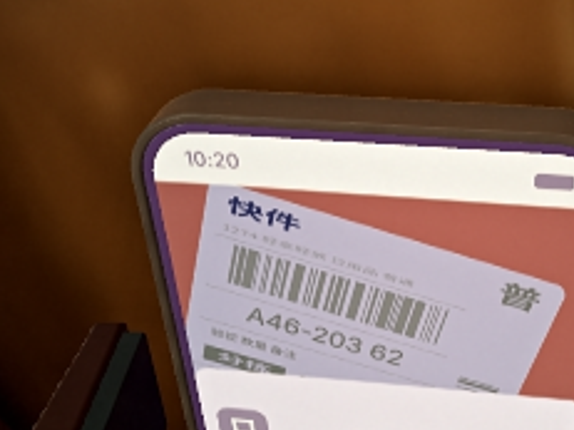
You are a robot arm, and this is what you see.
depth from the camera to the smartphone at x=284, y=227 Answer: Roughly 14.6 centimeters from the viewpoint.
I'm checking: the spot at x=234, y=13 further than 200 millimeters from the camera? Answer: no
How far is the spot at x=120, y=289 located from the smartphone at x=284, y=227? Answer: Straight line: 4.6 centimeters.
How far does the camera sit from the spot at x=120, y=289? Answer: Its depth is about 17.8 centimeters.
